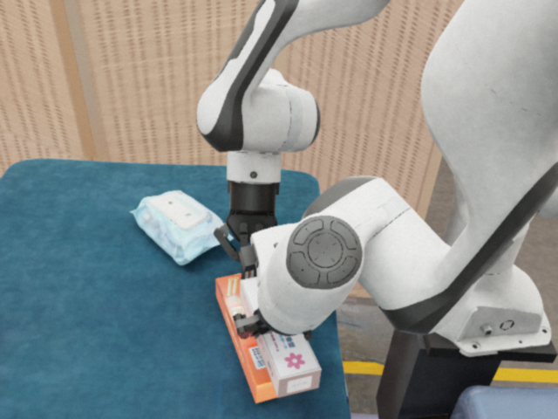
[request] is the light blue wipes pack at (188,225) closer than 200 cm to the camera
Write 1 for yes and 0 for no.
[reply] 1
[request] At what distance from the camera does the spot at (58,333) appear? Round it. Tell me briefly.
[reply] The spot at (58,333) sits about 86 cm away.
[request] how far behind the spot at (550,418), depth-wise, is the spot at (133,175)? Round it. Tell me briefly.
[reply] Close to 48 cm.
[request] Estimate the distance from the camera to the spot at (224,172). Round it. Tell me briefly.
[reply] 126 cm, roughly.
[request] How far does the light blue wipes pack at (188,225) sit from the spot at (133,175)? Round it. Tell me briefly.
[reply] ~32 cm
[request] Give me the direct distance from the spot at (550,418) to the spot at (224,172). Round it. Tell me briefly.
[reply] Looks like 81 cm.
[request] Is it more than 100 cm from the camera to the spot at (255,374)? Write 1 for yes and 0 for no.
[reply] 0
